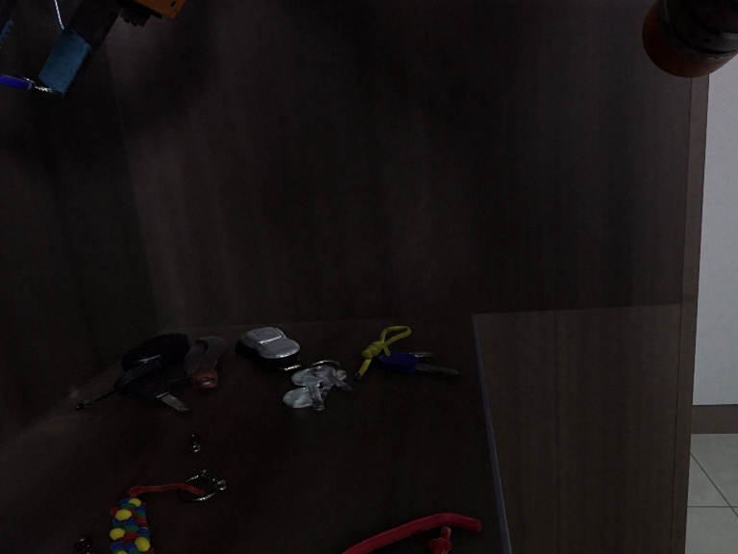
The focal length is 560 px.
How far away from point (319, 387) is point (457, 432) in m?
0.132

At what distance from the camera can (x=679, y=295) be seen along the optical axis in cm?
55.8

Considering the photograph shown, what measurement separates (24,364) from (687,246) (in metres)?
0.603

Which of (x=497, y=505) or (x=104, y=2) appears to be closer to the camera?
(x=497, y=505)

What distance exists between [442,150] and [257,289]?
0.818 feet

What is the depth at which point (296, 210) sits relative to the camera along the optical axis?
1.929 ft

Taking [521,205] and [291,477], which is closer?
[291,477]

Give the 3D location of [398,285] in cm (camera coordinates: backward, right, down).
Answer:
(-59.4, 3.1, 0.9)

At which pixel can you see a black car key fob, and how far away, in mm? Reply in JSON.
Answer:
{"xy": [143, 383], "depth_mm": 468}

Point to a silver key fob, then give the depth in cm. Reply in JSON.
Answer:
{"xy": [261, 340], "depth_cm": 51.0}

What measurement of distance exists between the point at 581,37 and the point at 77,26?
418 mm

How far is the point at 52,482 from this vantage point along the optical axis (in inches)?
13.87

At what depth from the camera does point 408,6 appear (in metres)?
0.523

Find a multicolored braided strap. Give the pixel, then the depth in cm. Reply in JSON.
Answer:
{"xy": [130, 538], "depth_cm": 27.9}

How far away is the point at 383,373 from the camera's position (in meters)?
0.465

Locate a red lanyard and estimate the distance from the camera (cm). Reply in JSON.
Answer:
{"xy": [413, 527], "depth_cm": 27.0}

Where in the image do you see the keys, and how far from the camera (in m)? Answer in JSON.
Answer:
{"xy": [405, 359], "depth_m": 0.467}

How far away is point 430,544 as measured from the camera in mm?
256

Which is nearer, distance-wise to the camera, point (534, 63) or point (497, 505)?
point (497, 505)

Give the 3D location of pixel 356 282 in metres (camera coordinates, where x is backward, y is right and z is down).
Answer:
(-0.599, -0.013, 0.006)

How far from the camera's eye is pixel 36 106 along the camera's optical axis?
466mm

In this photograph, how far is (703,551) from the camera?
4.025ft
